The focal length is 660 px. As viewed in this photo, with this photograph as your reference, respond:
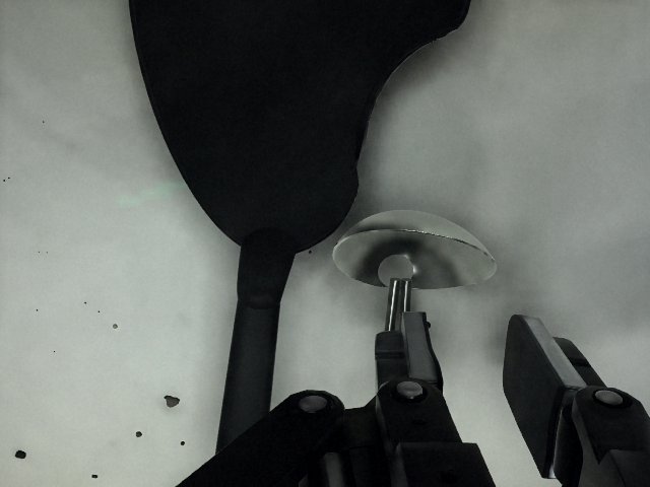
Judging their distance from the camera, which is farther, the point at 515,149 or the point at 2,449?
the point at 2,449

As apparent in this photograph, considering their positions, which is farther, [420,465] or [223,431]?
[223,431]

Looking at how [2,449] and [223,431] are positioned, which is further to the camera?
[2,449]

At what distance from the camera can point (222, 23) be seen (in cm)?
15.1

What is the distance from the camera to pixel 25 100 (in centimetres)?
15.8

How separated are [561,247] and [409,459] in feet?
0.301

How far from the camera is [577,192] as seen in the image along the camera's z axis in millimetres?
165

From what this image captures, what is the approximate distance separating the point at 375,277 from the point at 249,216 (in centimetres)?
3.8

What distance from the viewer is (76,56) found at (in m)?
0.156

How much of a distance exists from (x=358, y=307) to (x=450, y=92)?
0.059 m

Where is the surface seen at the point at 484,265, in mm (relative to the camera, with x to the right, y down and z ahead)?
(37, 5, 153)

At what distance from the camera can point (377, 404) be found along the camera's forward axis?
0.122 metres

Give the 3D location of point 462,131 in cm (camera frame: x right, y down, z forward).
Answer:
(3.4, -2.7, 16.1)

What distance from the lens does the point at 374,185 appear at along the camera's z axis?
0.164m

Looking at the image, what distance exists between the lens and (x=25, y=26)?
6.05 inches

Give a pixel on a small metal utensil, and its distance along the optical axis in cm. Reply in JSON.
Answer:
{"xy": [454, 261], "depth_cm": 16.3}

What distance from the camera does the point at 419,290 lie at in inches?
6.75

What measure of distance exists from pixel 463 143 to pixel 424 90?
1.6 cm
